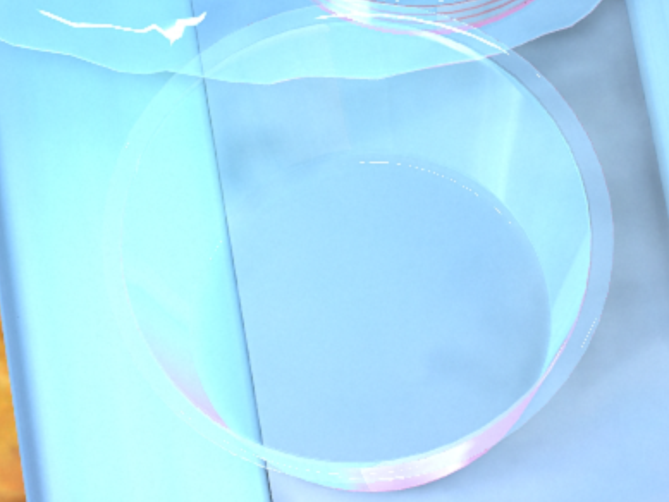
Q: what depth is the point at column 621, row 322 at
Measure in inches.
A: 47.2 in.
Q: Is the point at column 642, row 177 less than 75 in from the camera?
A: yes
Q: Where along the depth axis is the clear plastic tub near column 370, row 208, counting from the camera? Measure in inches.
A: About 47.7 in.
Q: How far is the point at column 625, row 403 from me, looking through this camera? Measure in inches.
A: Its depth is about 46.9 in.
